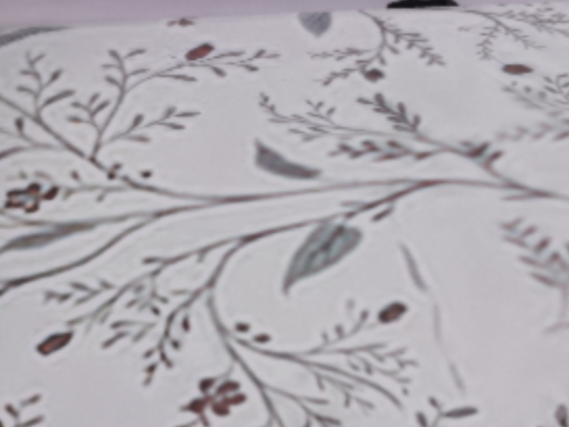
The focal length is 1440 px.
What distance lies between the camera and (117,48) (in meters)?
0.49

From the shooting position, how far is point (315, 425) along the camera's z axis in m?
0.33

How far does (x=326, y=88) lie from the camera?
45.6cm

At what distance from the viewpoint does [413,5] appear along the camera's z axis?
505mm

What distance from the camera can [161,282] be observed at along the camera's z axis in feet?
1.25

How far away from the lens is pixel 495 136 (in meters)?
0.42

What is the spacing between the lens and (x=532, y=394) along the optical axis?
33.6cm

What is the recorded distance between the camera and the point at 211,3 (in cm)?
53.6

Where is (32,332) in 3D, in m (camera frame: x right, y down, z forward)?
(-0.064, 0.031, 0.366)

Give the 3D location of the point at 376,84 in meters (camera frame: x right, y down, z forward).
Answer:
(0.029, -0.041, 0.455)

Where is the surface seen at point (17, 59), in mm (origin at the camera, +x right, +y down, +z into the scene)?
(-92, -53, 489)

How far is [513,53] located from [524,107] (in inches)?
1.31

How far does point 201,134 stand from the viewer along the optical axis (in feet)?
1.44

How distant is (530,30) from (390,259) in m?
0.13
